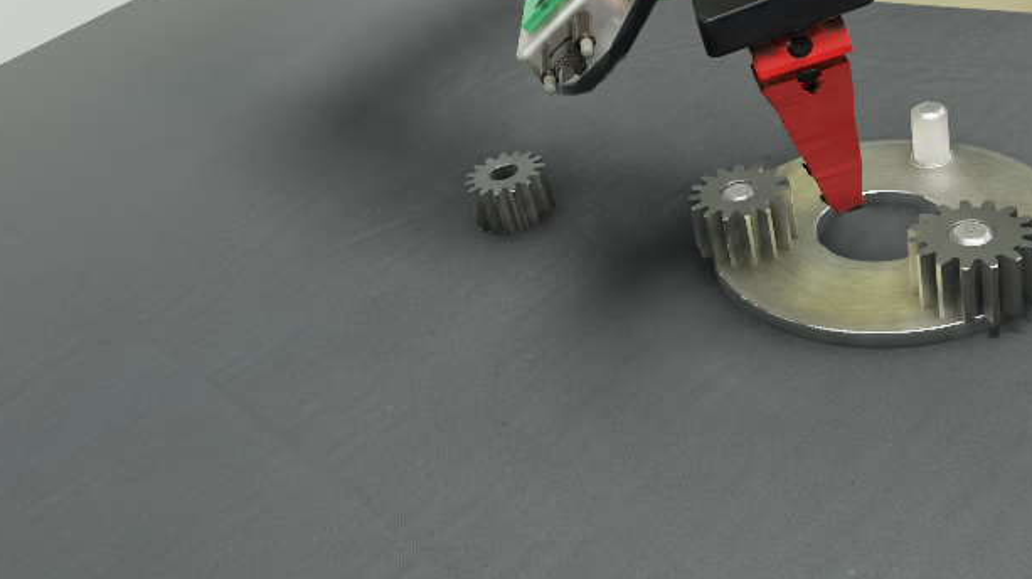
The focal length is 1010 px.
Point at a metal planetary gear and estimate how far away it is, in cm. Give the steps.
Position in the image: (933, 270)
Opposite edges: (973, 207), (973, 323)
Apparent size = 323 - 207 = 116 px
True size ~ 4.3 cm
Depth = focal length * true size / apparent size = 1010 * 4.3 / 116 = 37.4 cm
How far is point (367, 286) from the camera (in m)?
0.51
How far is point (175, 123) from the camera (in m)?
0.80
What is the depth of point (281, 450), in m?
0.42
